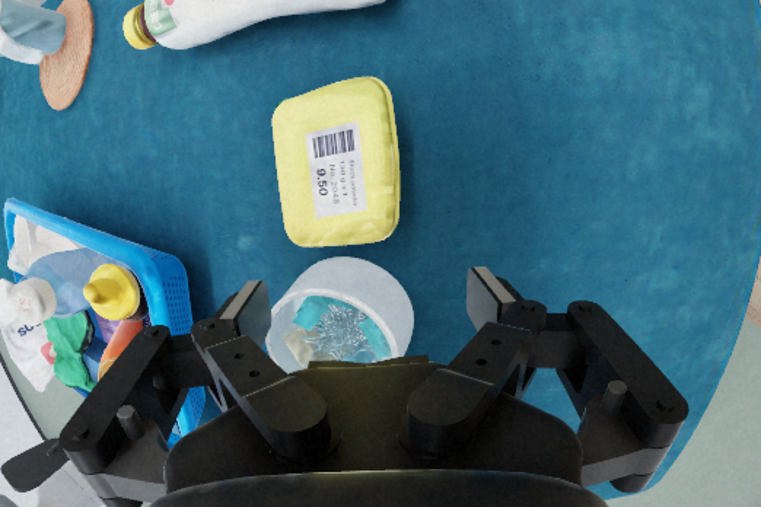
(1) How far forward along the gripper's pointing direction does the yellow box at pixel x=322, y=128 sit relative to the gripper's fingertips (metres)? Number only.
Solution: 0.061
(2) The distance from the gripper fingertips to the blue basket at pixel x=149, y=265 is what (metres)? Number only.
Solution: 0.190
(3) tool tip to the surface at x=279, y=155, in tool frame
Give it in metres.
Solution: 0.053 to the left, 0.055 up, 0.069 forward
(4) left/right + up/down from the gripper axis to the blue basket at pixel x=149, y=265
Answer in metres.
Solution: 0.168 to the left, 0.026 down
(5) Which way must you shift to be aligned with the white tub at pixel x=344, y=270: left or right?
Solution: left
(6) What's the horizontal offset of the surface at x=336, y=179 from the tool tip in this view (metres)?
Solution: 0.018 to the left
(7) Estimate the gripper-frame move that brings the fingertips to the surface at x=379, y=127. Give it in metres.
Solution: 0.007 to the right, 0.071 up, 0.052 forward
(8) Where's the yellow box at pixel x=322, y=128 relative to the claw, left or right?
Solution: left
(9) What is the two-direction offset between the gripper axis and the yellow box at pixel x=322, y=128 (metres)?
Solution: 0.025 to the left, 0.070 up
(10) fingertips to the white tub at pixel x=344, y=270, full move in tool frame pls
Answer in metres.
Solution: 0.015 to the left, 0.028 down, 0.096 forward
